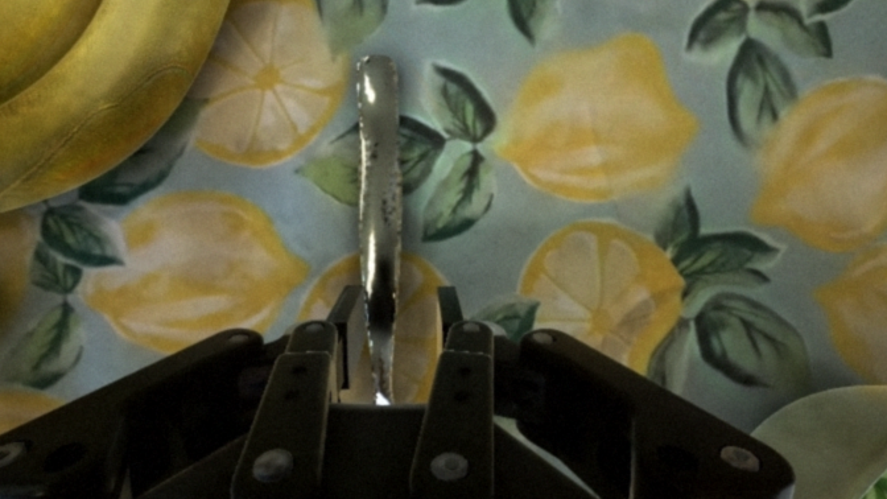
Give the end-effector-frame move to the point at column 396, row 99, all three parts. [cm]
0.2 centimeters to the left, 8.0 centimeters up and 3.0 centimeters forward
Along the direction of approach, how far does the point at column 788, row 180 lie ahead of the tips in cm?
~3.5 centimeters
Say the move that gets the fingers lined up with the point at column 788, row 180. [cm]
16.8 centimeters to the right and 4.6 centimeters up
